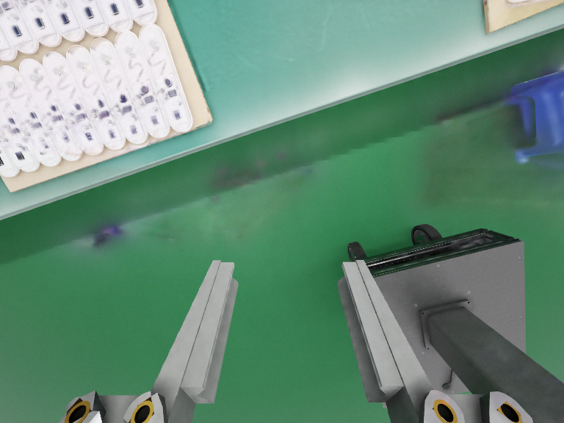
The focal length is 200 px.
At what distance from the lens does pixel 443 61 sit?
0.295 m

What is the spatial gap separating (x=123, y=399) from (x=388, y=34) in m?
0.439

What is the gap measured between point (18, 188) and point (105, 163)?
0.154m

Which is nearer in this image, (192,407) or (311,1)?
(192,407)

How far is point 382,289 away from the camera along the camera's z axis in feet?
2.295

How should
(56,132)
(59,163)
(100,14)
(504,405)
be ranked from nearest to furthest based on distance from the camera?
(504,405) → (100,14) → (56,132) → (59,163)

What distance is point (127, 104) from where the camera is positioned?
29.3 centimetres

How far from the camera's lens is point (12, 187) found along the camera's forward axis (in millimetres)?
333

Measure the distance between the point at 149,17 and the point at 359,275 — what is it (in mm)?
410

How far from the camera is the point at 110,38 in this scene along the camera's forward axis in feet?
0.936

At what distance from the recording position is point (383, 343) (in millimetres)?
80

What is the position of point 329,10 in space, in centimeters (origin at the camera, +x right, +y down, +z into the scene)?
(6.7, -28.4, 28.1)

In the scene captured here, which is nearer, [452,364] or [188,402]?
[188,402]

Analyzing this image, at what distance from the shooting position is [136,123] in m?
0.301

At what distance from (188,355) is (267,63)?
1.156 feet

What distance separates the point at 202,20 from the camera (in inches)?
11.20

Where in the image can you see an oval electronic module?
(132, 51)

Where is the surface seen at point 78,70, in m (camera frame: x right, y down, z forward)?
(-0.295, -0.203, 0.288)
